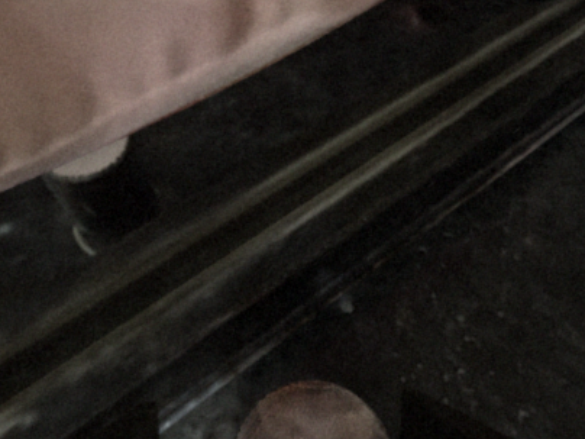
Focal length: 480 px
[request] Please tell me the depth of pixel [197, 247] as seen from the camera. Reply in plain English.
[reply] Looks like 13.1 cm.
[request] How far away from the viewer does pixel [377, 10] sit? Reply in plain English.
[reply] It's roughly 10.3 cm from the lens.
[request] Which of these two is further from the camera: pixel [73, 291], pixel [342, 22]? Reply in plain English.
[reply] Pixel [73, 291] is more distant.
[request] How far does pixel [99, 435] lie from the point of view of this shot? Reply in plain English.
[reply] About 7.1 cm.
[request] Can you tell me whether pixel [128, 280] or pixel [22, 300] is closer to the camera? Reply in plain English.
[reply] Pixel [22, 300] is in front.
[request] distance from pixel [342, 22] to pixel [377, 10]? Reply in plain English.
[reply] It's about 3.5 cm.
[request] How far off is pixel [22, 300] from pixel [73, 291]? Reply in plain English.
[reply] About 1.2 cm.
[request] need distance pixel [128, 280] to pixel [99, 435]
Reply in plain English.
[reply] That's roughly 5.4 cm.
